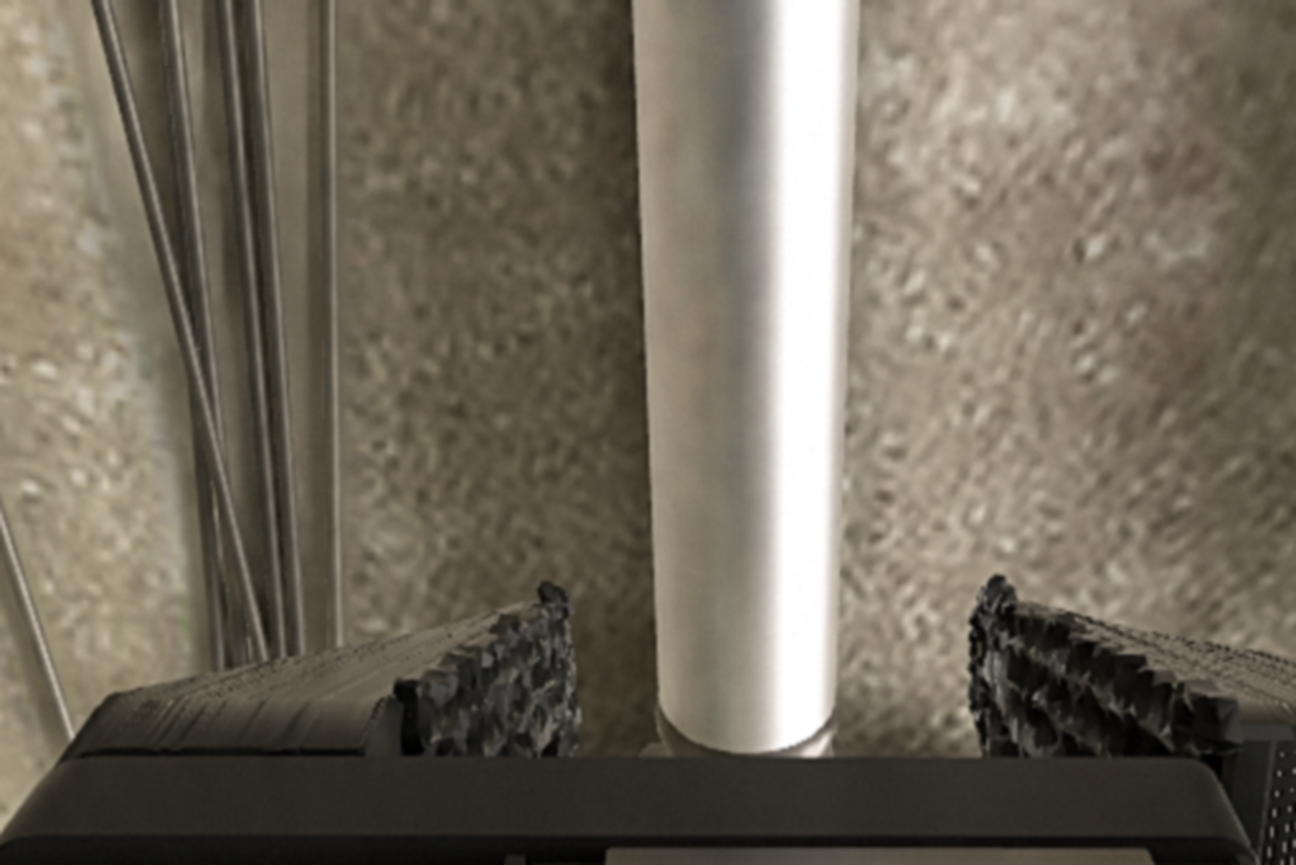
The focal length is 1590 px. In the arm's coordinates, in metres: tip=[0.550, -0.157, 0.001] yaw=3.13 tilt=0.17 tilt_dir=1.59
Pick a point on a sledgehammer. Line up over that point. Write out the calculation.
Sledgehammer: pixel (754, 315)
Where the gripper would land: (772, 573)
Offset right in the image ≈ -0.002 m
Offset up in the image ≈ 0.034 m
Image right, in the arm's axes = (cos(yaw), sin(yaw)) = (cos(3.13), sin(3.13)) = (-1.000, 0.012)
Image up, in the arm's axes = (-sin(yaw), cos(yaw)) = (-0.012, -1.000)
Move = offset right × image right + offset up × image up = -0.002 × (-1.000, 0.012) + 0.034 × (-0.012, -1.000) = (0.002, -0.034) m
Target = tip + move = (0.550, -0.157) + (0.002, -0.034) = (0.552, -0.191) m
Distance to move = √(0.002² + (-0.034)²) = 0.034 m
Lined up before the move (within 0.02 m)? 0.034 ≥ 0.02, so no
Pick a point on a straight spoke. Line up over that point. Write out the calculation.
Straight spoke: pixel (333, 602)
Where the gripper would land: (772, 573)
Offset right in the image ≈ -0.059 m
Offset up in the image ≈ -0.020 m
Image right, in the arm's axes = (cos(yaw), sin(yaw)) = (cos(3.13), sin(3.13)) = (-1.000, 0.012)
Image up, in the arm's axes = (-sin(yaw), cos(yaw)) = (-0.012, -1.000)
Move = offset right × image right + offset up × image up = -0.059 × (-1.000, 0.012) + (-0.020) × (-0.012, -1.000) = (0.059, 0.019) m
Target = tip + move = (0.550, -0.157) + (0.059, 0.019) = (0.609, -0.138) m
Distance to move = √(0.059² + 0.019²) = 0.062 m
Lined up before the move (within 0.02 m)? 0.062 ≥ 0.02, so no
